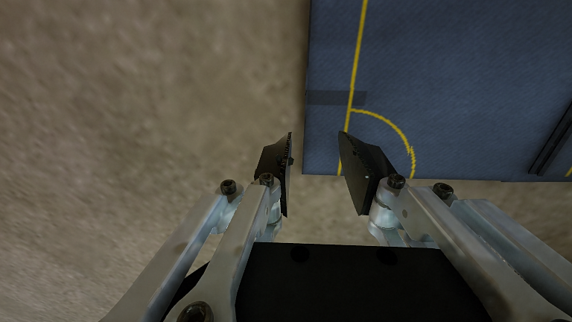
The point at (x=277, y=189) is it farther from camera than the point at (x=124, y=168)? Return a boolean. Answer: False
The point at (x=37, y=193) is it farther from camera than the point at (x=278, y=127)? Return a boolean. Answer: True
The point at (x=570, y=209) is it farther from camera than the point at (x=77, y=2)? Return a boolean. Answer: True
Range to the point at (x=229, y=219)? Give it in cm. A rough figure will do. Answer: 6 centimetres.
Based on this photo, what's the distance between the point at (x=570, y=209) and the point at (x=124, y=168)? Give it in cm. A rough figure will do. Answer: I get 40 centimetres.
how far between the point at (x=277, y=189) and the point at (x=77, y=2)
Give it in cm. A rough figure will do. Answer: Estimated: 18 centimetres.
